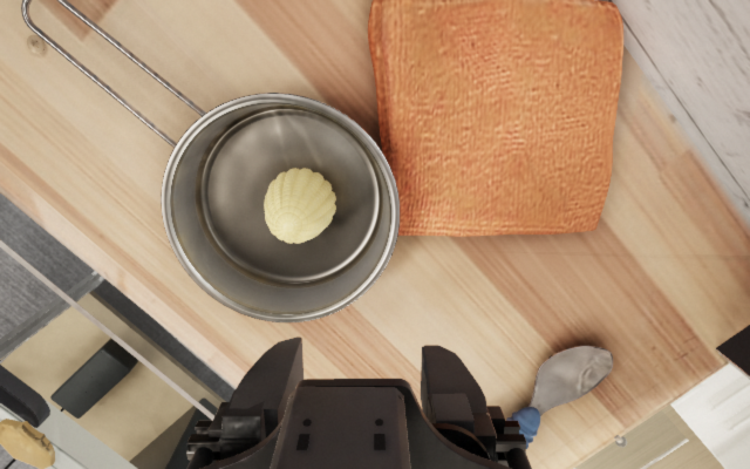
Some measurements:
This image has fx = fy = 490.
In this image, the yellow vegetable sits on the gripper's left.
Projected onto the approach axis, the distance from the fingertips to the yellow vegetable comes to 1.8 cm.
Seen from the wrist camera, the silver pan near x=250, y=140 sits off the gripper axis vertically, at 7.8 cm up.
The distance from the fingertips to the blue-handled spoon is 12.5 cm.
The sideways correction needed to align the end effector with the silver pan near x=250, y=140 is 5.0 cm left.
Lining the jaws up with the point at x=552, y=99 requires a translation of 7.9 cm right and 9.6 cm up.
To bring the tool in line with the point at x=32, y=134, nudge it left.
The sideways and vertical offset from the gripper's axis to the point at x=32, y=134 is 14.6 cm left and 8.1 cm up.
